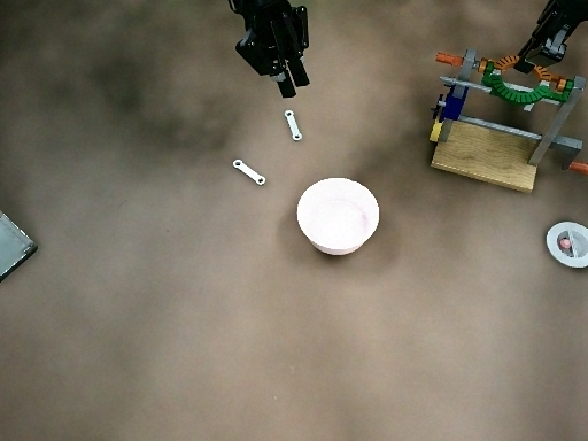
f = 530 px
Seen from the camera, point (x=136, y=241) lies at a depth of 0.829 metres.
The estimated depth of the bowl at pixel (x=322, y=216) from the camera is 0.833 metres.
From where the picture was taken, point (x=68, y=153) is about 0.917 metres away.
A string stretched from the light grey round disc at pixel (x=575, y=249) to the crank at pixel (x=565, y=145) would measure 0.155 metres.
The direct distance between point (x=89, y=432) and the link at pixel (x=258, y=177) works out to 0.442 metres.
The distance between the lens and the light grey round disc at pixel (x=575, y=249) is 0.781 metres.
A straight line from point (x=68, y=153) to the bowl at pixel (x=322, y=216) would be 0.454 metres long.
